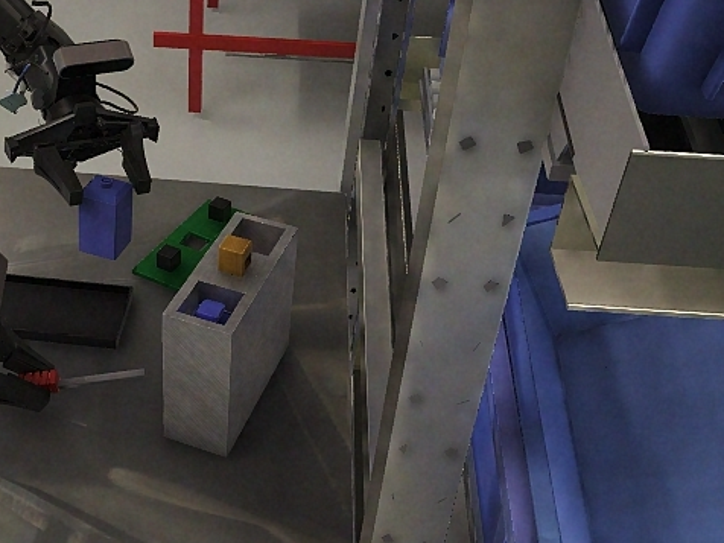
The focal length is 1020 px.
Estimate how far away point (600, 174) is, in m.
0.48
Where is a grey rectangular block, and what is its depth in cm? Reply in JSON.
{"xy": [250, 260], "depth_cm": 93.8}
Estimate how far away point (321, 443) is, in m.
0.98
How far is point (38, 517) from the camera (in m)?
0.90
